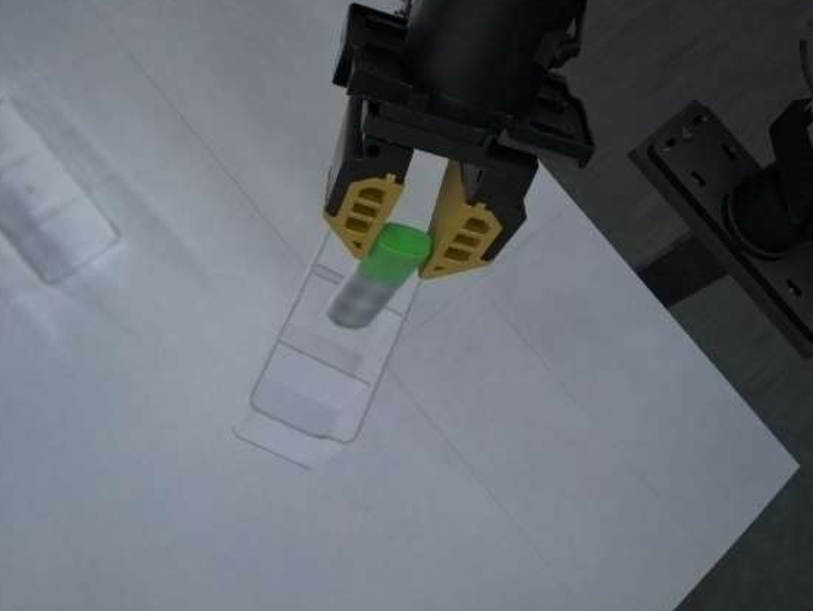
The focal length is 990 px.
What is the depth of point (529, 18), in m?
0.351
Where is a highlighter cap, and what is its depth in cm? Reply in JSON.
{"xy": [395, 263], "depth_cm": 43.8}
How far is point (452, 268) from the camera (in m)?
0.436
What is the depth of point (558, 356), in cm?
70.0
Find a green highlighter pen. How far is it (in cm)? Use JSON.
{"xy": [342, 307], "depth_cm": 50.7}
